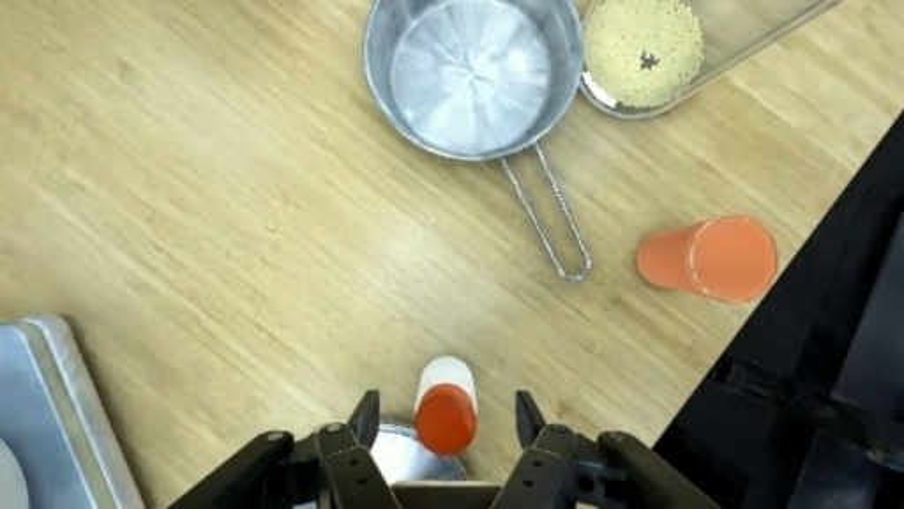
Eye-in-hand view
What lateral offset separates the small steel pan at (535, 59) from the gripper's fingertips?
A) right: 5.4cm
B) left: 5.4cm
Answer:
A) right: 5.4cm
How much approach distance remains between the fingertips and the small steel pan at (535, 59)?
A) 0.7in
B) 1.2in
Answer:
B) 1.2in
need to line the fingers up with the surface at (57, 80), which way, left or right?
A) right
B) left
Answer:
B) left
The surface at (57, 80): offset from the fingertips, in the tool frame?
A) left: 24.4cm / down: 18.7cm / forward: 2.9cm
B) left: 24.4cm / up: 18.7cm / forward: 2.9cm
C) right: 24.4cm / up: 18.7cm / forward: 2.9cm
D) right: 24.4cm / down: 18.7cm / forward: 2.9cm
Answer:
B) left: 24.4cm / up: 18.7cm / forward: 2.9cm
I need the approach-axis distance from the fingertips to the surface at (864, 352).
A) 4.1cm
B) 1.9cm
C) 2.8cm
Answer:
A) 4.1cm
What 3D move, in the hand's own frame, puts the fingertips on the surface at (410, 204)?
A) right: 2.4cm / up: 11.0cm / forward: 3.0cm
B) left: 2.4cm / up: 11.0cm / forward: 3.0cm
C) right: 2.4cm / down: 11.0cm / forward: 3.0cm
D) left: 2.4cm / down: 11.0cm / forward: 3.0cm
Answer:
B) left: 2.4cm / up: 11.0cm / forward: 3.0cm
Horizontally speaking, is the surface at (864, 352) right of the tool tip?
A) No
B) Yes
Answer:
B) Yes
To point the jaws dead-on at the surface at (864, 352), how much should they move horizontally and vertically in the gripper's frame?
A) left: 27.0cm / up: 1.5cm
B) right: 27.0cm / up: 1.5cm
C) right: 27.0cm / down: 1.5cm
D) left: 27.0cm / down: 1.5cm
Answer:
B) right: 27.0cm / up: 1.5cm
